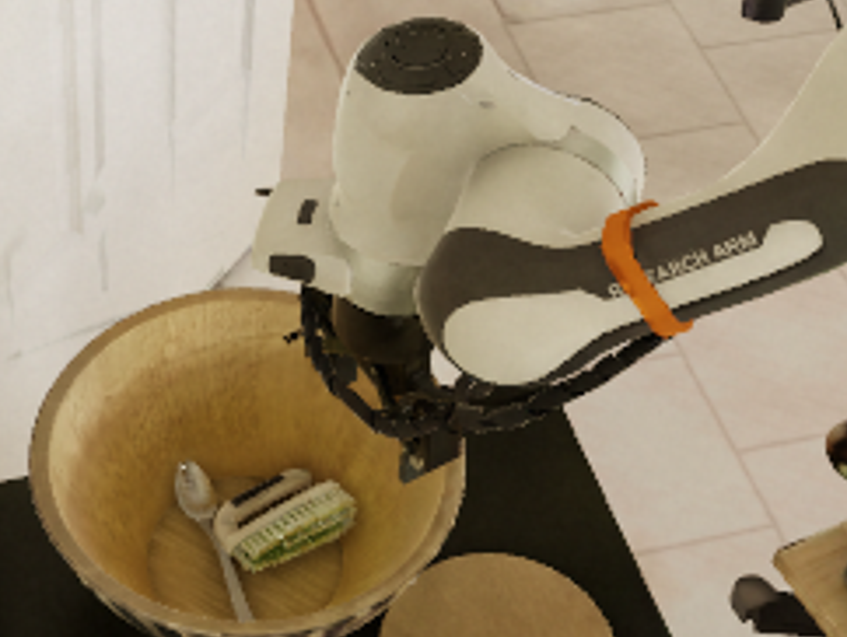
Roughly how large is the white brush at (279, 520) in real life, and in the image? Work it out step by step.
Real size ≈ 10.3 cm
Endpoints: (224, 548), (342, 489)
Size in the image = √((342 - 224)² + (548 - 489)²) = 132 px
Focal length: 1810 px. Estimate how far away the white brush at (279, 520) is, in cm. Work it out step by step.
Depth = focal length · real size / size in the image = 1810 · 10.3 / 132 = 141.2 cm
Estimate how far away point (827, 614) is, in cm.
144.8
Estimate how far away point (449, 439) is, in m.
1.166
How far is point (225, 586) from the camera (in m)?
1.388
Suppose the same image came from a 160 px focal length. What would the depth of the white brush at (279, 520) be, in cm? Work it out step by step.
Depth = focal length · real size / size in the image = 160 · 10.3 / 132 = 12.5 cm
